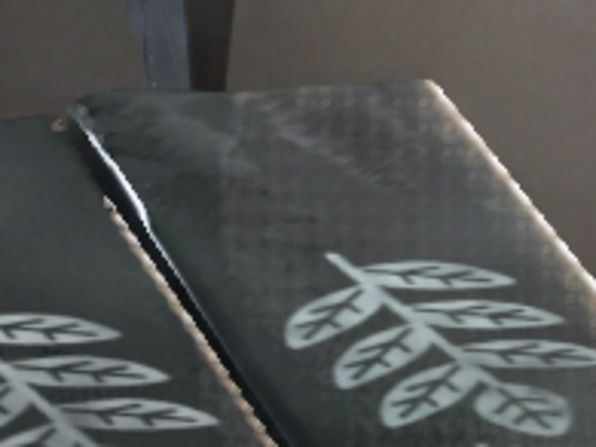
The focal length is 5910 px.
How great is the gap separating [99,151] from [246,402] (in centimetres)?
4.5

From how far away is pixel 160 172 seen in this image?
1.691 feet

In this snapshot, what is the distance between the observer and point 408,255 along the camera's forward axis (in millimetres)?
506

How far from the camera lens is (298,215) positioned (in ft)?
1.68

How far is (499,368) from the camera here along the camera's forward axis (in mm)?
488

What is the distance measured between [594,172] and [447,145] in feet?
0.48

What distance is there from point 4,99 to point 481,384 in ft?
0.64

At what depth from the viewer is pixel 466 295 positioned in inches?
19.68

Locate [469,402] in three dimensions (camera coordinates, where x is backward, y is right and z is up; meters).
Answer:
(-0.482, 0.014, -0.015)

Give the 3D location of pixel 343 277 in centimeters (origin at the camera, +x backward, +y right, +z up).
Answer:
(-50.1, 0.4, -0.5)

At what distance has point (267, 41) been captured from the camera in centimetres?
69.2

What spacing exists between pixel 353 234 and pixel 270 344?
0.02 m

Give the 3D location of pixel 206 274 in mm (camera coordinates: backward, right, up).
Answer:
(-499, -8, -4)

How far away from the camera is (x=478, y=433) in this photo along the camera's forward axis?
1.567ft

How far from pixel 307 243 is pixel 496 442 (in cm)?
3.7

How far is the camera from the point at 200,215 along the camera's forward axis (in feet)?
1.67

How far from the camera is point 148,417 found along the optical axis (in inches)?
18.77
